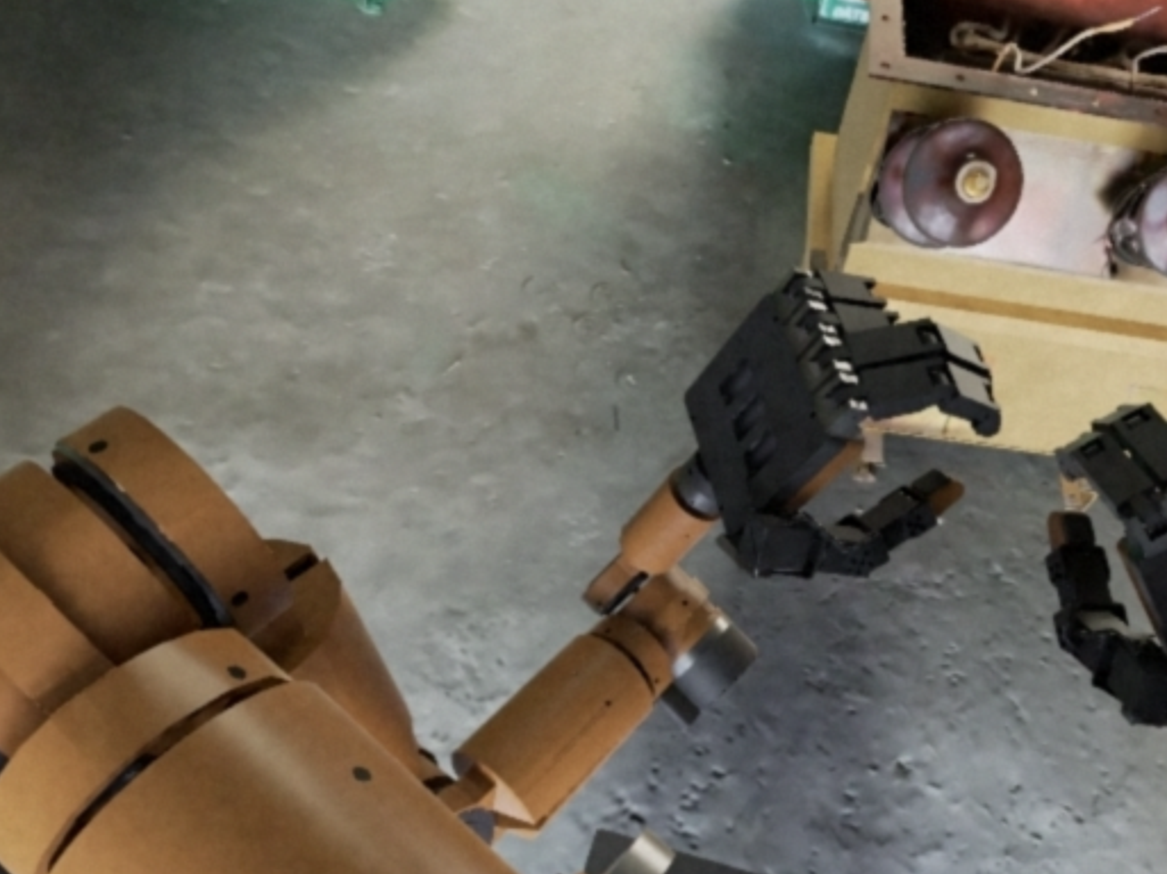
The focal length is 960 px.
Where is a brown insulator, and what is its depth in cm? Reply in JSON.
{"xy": [938, 180], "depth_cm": 104.2}
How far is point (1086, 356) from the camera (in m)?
1.626
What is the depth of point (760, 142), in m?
2.321
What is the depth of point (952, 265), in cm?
147.5
